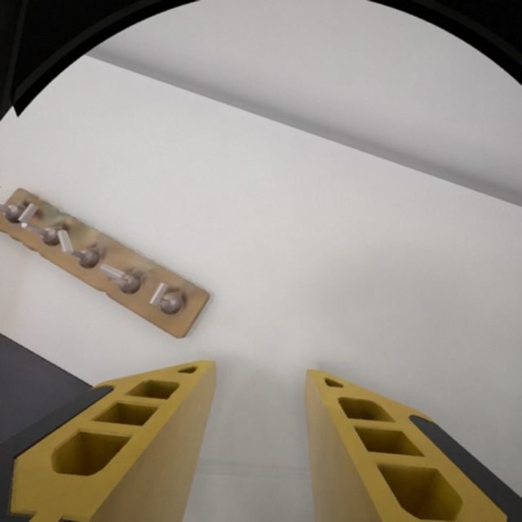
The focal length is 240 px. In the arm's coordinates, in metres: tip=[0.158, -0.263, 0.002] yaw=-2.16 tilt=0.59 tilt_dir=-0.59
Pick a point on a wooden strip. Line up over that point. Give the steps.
Wooden strip: pixel (174, 303)
Going straight down, the gripper lands at: (260, 371)
Offset right in the image ≈ -0.038 m
Offset up in the image ≈ 0.025 m
Image right, in the arm's axes = (cos(yaw), sin(yaw)) = (cos(-2.16), sin(-2.16)) = (-0.556, -0.831)
Image up, in the arm's axes = (-sin(yaw), cos(yaw)) = (0.831, -0.556)
Move = offset right * image right + offset up * image up = -0.038 * (-0.556, -0.831) + 0.025 * (0.831, -0.556) = (0.042, 0.018) m
Target = tip + move = (0.158, -0.263) + (0.042, 0.018) = (0.200, -0.245) m
Length of the move = sqrt(0.042^2 + 0.018^2) = 0.046 m
Already lined up (within 0.02 m)? 0.046 >= 0.02, so no
